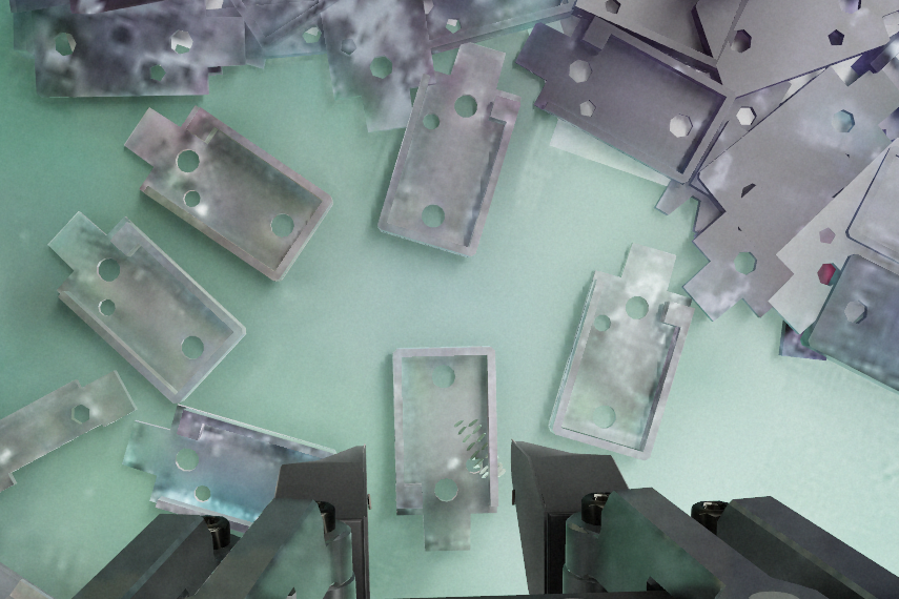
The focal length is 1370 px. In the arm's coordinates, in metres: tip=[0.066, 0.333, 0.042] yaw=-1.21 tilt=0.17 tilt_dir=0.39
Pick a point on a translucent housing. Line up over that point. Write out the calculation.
Translucent housing: at (433, 434)
Where the gripper would land: (431, 450)
Gap right in the image ≈ 0.000 m
Gap up in the image ≈ 0.003 m
Image right, in the arm's axes = (cos(yaw), sin(yaw)) = (cos(-1.21), sin(-1.21)) = (0.353, -0.936)
Image up, in the arm's axes = (-sin(yaw), cos(yaw)) = (0.936, 0.353)
Move = gap right × image right + gap up × image up = 0.000 × (0.353, -0.936) + 0.003 × (0.936, 0.353) = (0.003, 0.001) m
Goal = tip + move = (0.066, 0.333) + (0.003, 0.001) = (0.069, 0.334) m
Distance to move = √(0.003² + 0.001²) = 0.003 m
Already lined up (within 0.02 m)? 0.003 < 0.02, so yes
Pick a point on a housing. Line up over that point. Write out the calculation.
Housing: at (429, 166)
Where the gripper would land: (431, 450)
Gap right in the image ≈ 0.001 m
Gap up in the image ≈ 0.053 m
Image right, in the arm's axes = (cos(yaw), sin(yaw)) = (cos(-1.21), sin(-1.21)) = (0.353, -0.936)
Image up, in the arm's axes = (-sin(yaw), cos(yaw)) = (0.936, 0.353)
Move = gap right × image right + gap up × image up = 0.001 × (0.353, -0.936) + 0.053 × (0.936, 0.353) = (0.050, 0.018) m
Goal = tip + move = (0.066, 0.333) + (0.050, 0.018) = (0.116, 0.351) m
Distance to move = √(0.050² + 0.018²) = 0.053 m
Already lined up (within 0.02 m)? 0.053 ≥ 0.02, so no
